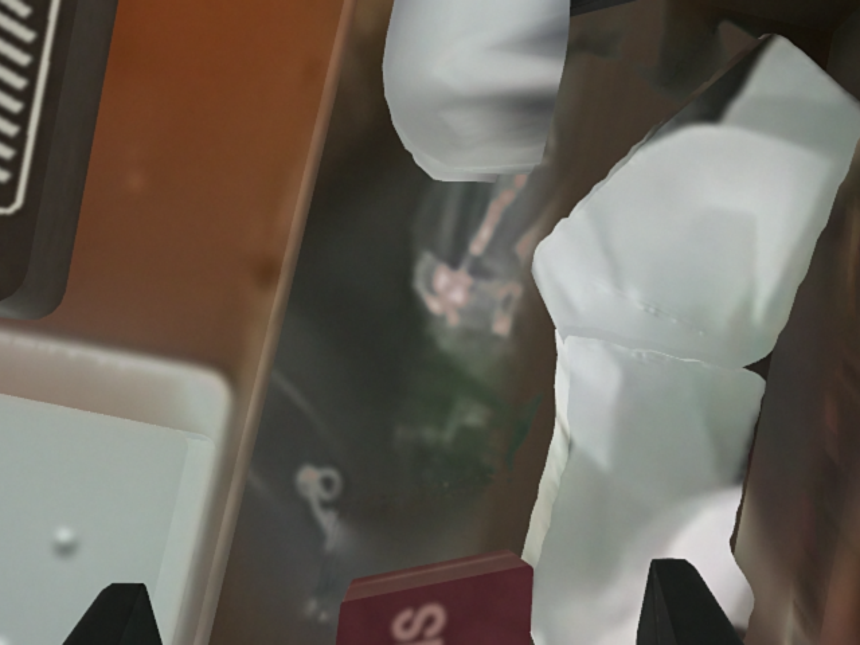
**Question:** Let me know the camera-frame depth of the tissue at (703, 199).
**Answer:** 0.305 metres

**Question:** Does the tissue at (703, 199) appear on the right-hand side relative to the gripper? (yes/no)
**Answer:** yes

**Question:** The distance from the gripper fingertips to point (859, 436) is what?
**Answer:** 0.180 metres

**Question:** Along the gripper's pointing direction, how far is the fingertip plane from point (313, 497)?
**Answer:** 0.149 metres

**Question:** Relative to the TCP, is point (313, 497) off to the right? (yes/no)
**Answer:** no

